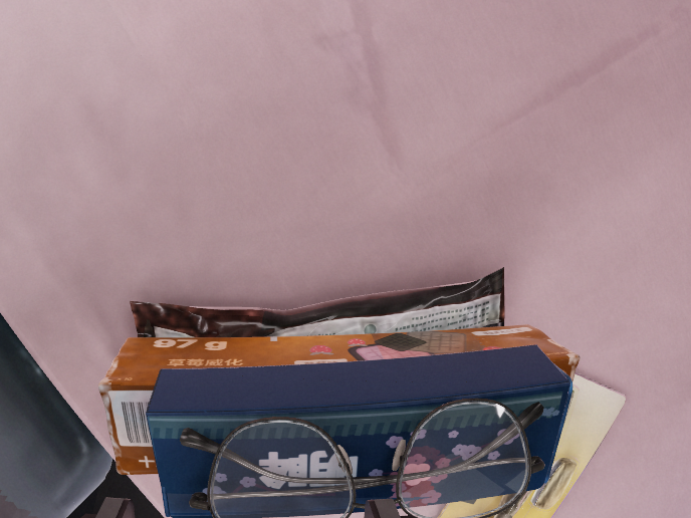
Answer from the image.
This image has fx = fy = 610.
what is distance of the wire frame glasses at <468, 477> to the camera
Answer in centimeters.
21.8

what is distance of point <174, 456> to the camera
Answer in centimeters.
21.9

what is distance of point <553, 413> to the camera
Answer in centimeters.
23.3

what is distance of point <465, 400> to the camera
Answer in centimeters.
22.1

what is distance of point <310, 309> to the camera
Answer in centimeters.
31.3

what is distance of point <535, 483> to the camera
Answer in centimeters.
24.7

